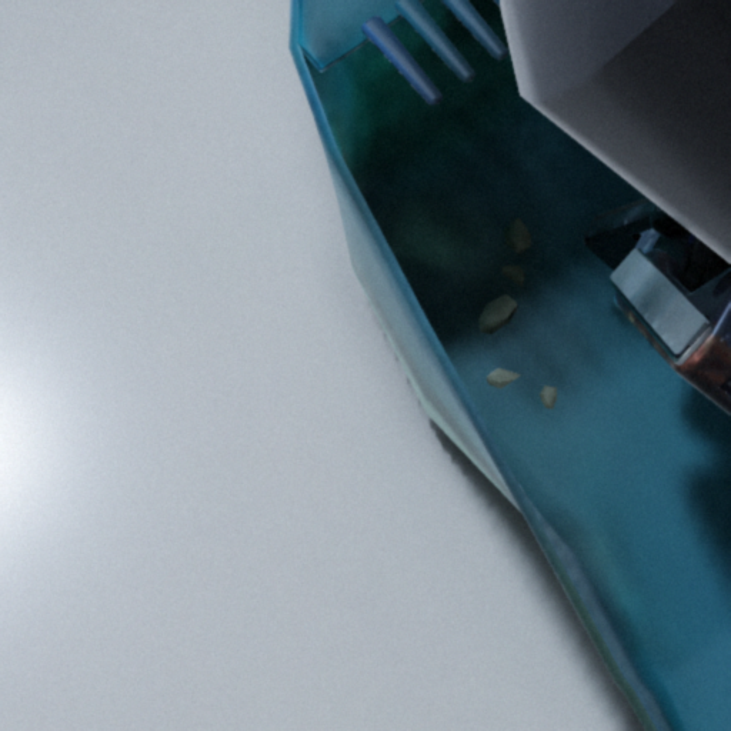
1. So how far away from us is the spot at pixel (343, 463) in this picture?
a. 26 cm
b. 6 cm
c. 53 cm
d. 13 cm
c.
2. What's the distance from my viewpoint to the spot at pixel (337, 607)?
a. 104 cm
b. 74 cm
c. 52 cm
c.
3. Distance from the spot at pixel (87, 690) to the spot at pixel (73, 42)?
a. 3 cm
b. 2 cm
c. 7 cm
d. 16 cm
d.
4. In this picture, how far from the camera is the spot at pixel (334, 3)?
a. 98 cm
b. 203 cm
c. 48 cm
c.
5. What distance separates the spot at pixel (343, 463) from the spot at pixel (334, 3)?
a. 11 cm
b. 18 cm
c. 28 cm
a.
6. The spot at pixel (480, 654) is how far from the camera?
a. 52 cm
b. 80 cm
a.
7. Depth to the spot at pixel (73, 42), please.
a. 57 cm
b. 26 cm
a.
